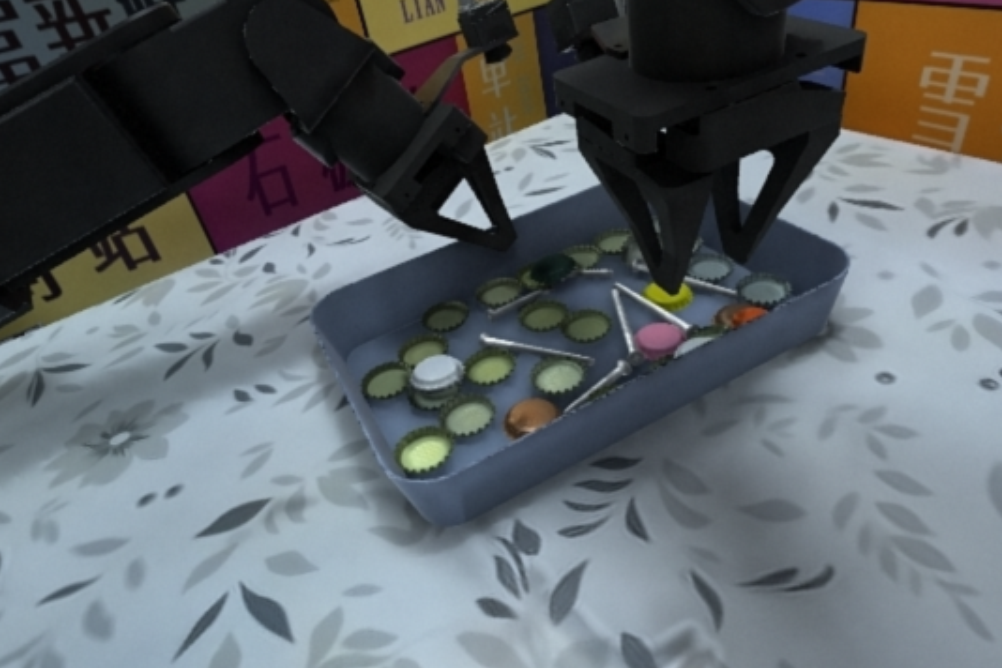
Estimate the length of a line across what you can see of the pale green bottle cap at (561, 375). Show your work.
Physical size ≈ 3.2 cm
Opposite edges: (529, 375), (586, 375)
Apparent size = 586 - 529 = 57 px
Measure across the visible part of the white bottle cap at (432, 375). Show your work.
Physical size ≈ 3.1 cm
Opposite edges: (412, 386), (461, 362)
Apparent size = √((461 - 412)² + (386 - 362)²) = 55 px
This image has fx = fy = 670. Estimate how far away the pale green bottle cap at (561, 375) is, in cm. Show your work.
Depth = focal length × physical size / apparent size = 670 × 3.2 / 57 = 37.6 cm
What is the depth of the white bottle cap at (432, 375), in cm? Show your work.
Depth = focal length × physical size / apparent size = 670 × 3.1 / 55 = 37.8 cm
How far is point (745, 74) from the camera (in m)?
0.235
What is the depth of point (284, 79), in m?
0.335
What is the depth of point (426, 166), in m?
0.412
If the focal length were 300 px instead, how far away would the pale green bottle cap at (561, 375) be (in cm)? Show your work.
Depth = focal length × physical size / apparent size = 300 × 3.2 / 57 = 16.8 cm
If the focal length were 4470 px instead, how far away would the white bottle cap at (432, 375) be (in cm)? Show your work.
Depth = focal length × physical size / apparent size = 4470 × 3.1 / 55 = 251.9 cm
